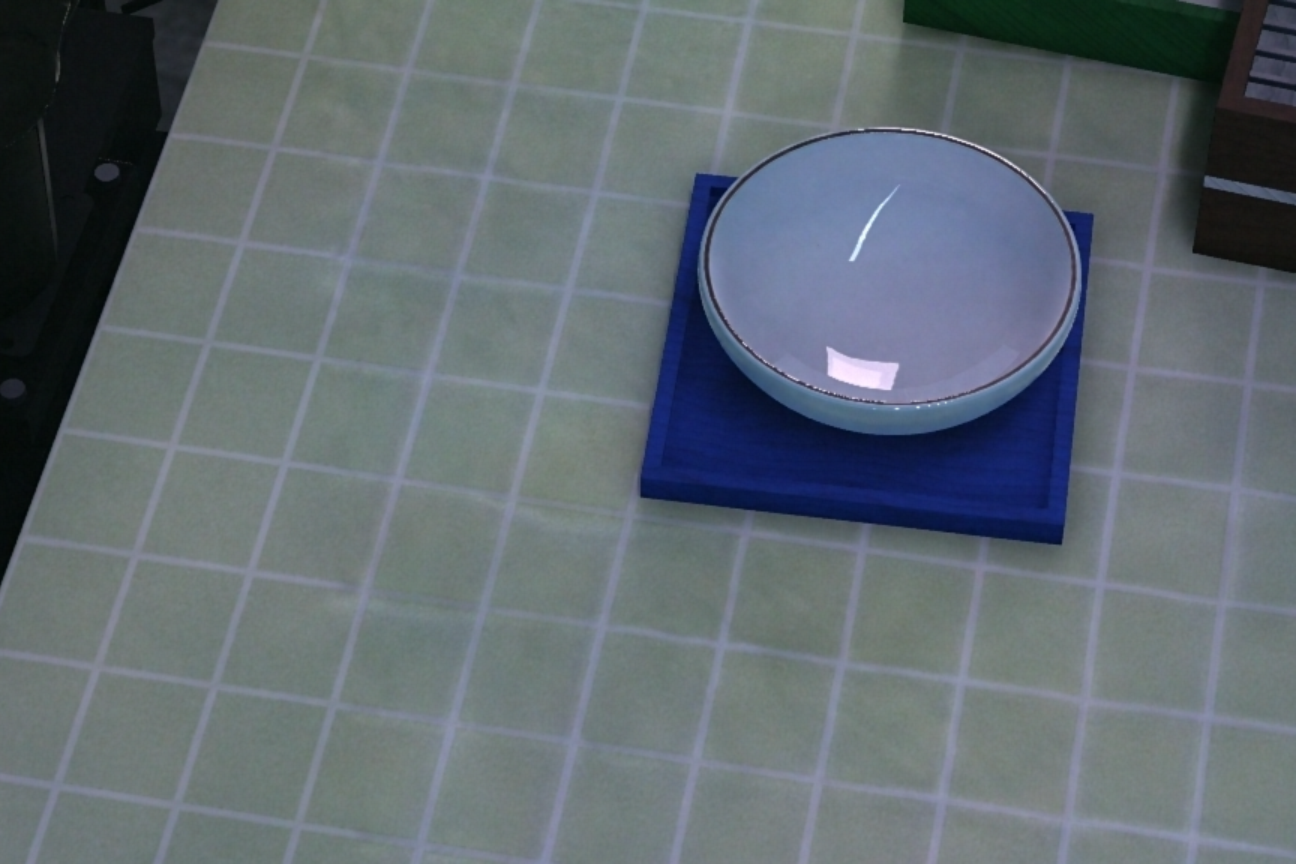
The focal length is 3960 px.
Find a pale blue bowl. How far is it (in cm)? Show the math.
Pixel: (911, 318)
Edges: (699, 281), (1081, 281)
Span in pixels = 1081 - 699 = 382 px
True span ≈ 12.7 cm
Distance from the camera = focal length · true span / span in pixels = 3960 · 12.7 / 382 = 131.7 cm
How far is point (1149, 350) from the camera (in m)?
1.357
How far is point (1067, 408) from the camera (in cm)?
132.7
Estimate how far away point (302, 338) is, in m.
1.367
